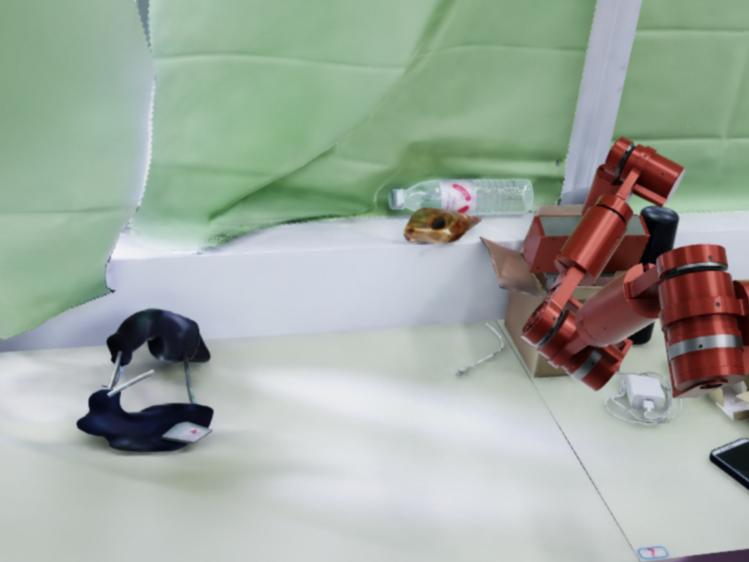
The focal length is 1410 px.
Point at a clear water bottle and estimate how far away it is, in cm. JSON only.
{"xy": [505, 189], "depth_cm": 221.3}
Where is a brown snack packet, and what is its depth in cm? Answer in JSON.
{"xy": [447, 227], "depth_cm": 214.3}
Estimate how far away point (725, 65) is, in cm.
227.6
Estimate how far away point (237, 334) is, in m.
2.136
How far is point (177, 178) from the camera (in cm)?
205.0
